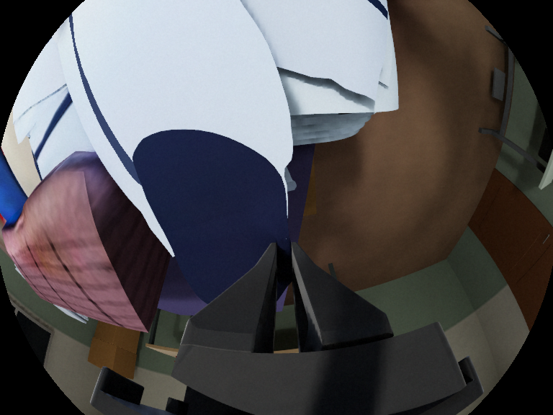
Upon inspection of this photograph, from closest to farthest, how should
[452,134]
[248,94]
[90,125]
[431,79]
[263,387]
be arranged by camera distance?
[263,387] → [248,94] → [90,125] → [431,79] → [452,134]

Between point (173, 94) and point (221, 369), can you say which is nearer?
point (221, 369)

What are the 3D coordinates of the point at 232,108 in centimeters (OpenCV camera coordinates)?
(-2.2, -5.0, 8.9)

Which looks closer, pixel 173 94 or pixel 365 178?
pixel 173 94

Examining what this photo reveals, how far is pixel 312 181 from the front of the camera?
0.732 m

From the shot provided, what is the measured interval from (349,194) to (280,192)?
125.0 cm

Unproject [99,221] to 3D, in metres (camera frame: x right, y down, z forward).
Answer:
(-0.162, 0.013, 0.126)

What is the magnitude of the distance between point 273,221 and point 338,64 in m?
0.122

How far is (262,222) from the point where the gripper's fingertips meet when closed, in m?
0.021

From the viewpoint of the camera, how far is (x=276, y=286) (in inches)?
3.85

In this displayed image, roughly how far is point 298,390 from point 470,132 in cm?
194.8

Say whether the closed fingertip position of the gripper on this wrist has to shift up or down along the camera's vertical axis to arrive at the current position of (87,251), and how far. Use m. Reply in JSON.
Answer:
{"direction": "down", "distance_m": 0.023}

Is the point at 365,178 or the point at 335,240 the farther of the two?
the point at 335,240

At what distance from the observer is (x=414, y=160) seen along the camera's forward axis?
3.629 feet

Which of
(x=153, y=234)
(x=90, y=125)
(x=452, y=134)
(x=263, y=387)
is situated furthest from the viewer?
(x=452, y=134)

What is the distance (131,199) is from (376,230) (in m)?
1.714

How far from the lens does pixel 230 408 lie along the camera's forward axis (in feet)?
0.152

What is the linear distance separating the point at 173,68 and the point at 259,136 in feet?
0.214

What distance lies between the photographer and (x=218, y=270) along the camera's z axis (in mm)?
162

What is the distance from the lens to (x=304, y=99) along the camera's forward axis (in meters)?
0.134

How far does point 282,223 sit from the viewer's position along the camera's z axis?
0.368 feet

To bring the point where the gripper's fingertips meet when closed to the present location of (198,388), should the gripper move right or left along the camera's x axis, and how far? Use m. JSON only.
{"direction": "left", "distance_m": 0.021}

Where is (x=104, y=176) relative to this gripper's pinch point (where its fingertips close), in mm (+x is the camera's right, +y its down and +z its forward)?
(-176, -57, 24)

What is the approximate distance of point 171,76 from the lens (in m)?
0.080

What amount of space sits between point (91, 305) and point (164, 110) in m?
0.357

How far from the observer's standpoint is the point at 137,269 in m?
0.213

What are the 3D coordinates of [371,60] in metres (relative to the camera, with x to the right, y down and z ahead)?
(0.076, -0.117, 0.111)
